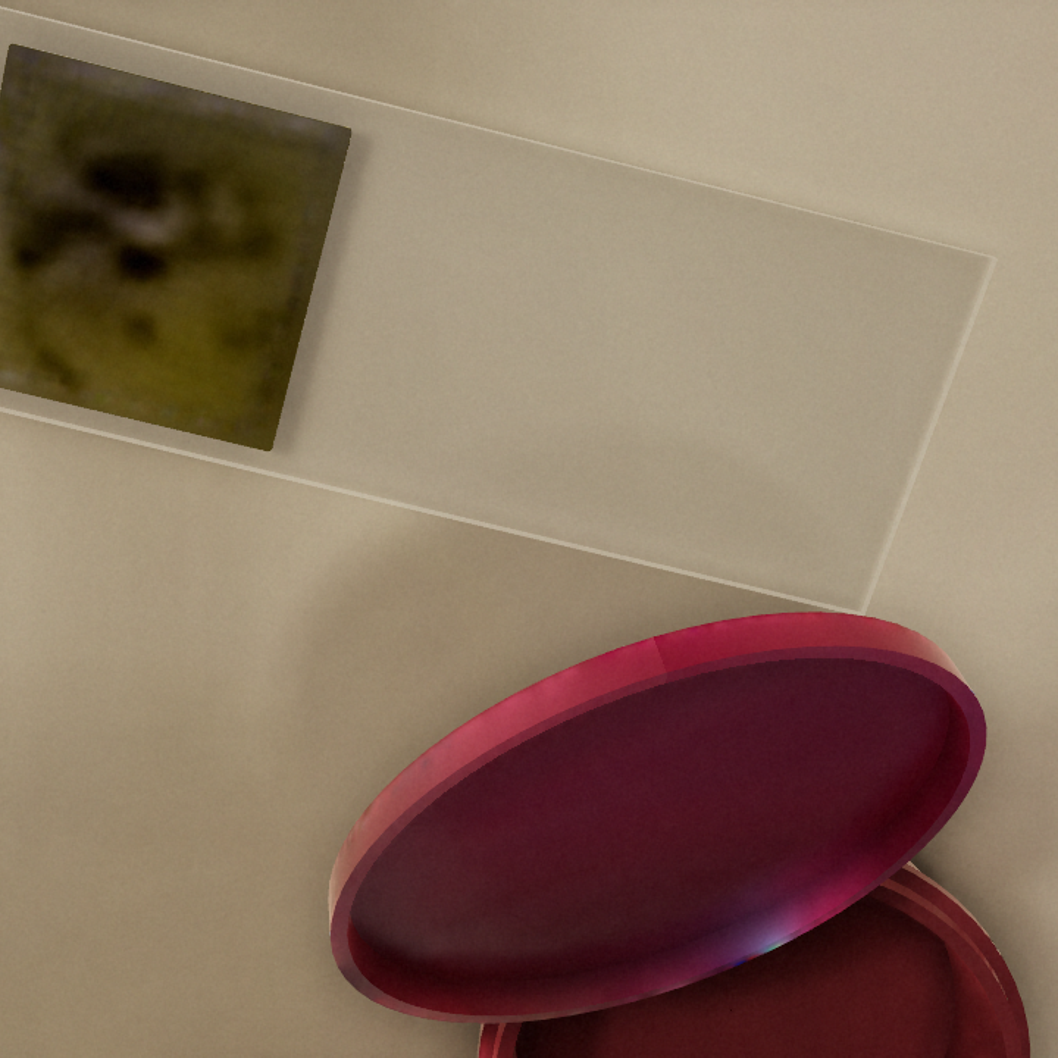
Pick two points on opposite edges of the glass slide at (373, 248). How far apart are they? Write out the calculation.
Real span ~ 2.6 cm
Edges: (317, 487), (407, 108)
Span in the image = sqrt((407 - 317)**2 + (487 - 108)**2) = 390 px
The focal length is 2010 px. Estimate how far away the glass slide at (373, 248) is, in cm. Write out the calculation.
Depth = focal length * real span / span in the image = 2010 * 2.6 / 390 = 13.4 cm
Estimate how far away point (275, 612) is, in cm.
13.9
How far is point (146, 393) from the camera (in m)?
0.132
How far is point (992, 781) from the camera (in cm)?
14.2
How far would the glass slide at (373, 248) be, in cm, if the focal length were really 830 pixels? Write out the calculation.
Depth = focal length * real span / span in the image = 830 * 2.6 / 390 = 5.5 cm
